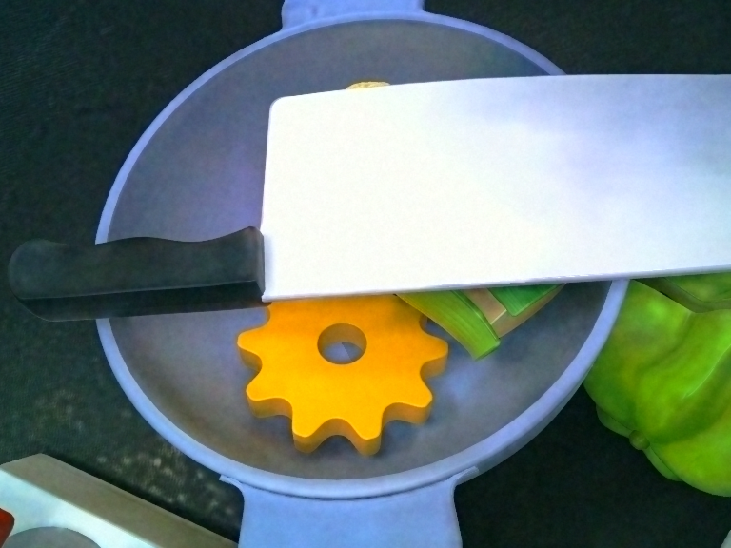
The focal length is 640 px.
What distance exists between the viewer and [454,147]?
0.450ft

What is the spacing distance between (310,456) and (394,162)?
0.073 metres

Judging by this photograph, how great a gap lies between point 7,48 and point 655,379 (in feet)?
0.911

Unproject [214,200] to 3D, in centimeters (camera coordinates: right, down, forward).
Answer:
(-4.4, -2.1, 18.5)

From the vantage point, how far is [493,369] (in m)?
0.166

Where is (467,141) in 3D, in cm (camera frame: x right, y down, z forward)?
(2.2, -2.9, 13.7)

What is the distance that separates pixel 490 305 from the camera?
0.142 m

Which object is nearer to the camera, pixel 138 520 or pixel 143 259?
pixel 143 259

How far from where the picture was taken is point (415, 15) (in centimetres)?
16.1

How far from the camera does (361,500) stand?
11.3 cm

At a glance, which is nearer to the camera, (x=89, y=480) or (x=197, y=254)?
(x=197, y=254)

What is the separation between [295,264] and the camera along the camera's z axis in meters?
0.129

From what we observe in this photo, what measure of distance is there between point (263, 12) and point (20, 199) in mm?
115

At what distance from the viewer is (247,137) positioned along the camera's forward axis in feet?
0.607

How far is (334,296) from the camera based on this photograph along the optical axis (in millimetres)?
126

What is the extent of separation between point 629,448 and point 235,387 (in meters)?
0.101

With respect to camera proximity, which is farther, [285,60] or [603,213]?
[285,60]
